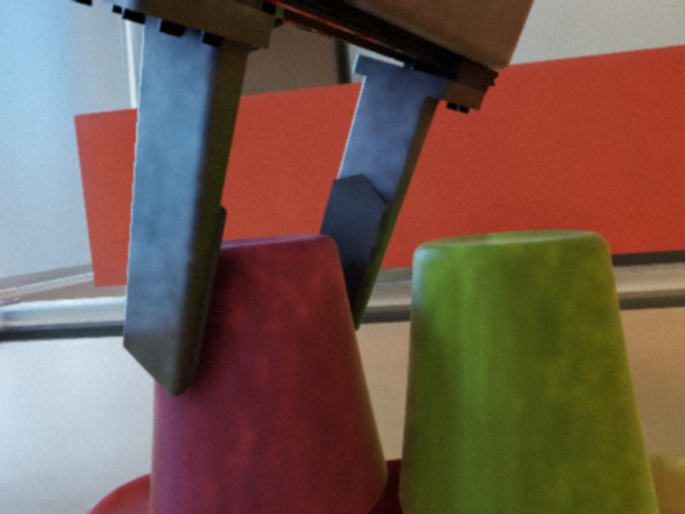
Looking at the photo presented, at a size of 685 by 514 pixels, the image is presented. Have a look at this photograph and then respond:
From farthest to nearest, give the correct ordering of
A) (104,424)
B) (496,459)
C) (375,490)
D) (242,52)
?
(104,424) > (375,490) > (496,459) > (242,52)

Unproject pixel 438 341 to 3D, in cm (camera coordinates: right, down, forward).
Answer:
(2.6, 2.3, 13.2)

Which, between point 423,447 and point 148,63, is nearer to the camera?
point 148,63

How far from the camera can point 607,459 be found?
0.12m

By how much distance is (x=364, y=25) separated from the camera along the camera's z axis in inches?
4.66

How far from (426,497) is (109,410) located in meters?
0.45

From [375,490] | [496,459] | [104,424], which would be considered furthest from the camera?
[104,424]

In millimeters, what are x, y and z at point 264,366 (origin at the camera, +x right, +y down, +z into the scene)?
(-20, 29, 131)

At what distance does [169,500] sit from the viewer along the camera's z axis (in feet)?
0.45

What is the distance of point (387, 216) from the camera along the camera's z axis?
0.17 m

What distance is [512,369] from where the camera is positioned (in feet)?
0.39

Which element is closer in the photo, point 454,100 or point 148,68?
point 148,68

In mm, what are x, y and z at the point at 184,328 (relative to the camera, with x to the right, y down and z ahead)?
(-37, 17, 118)

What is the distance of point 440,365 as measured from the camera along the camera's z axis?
13.1cm

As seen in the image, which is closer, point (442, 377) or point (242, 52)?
point (242, 52)

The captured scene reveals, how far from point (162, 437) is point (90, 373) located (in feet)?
1.87

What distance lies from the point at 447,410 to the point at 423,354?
17mm

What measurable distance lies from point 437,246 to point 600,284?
43mm

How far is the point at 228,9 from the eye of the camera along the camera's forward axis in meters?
0.09

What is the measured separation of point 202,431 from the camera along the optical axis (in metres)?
0.13

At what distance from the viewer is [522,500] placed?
11.8cm

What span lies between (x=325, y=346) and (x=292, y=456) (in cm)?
3.0

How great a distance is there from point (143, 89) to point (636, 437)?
148 mm
